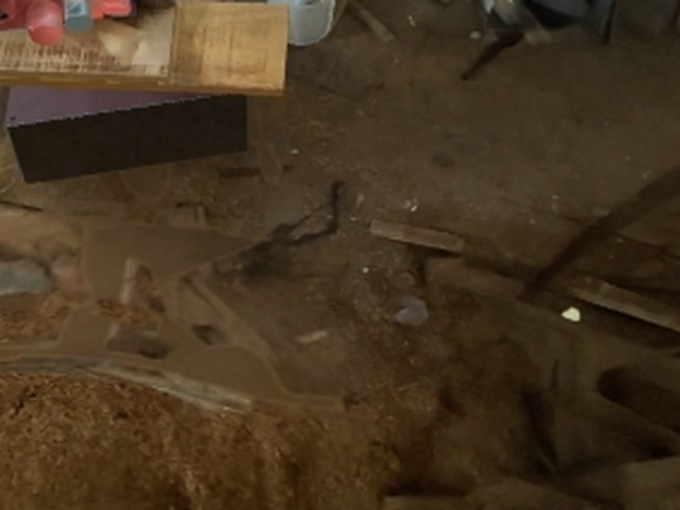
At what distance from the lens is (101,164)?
2.968m

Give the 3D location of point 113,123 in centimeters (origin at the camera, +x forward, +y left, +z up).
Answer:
(283.3, 54.5, 31.7)

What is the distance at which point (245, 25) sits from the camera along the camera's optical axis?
2.252 meters

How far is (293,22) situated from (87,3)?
3.690 ft

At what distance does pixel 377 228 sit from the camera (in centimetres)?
299.6

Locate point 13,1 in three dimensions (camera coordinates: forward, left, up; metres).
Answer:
(2.158, 0.604, 0.469)

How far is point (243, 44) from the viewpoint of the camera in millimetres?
2229

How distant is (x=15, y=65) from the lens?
2.160 meters

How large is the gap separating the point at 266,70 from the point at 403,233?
2.926 feet

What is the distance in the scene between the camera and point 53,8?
2145mm

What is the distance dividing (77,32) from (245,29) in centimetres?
31.6

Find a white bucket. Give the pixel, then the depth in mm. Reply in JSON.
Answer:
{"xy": [305, 1], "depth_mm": 3365}

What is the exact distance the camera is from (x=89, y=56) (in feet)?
7.143

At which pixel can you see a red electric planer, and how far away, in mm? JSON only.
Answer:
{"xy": [51, 3], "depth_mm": 2147}

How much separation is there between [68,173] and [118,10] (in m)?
0.850

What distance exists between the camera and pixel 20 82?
7.139 ft

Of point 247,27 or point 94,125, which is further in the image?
point 94,125
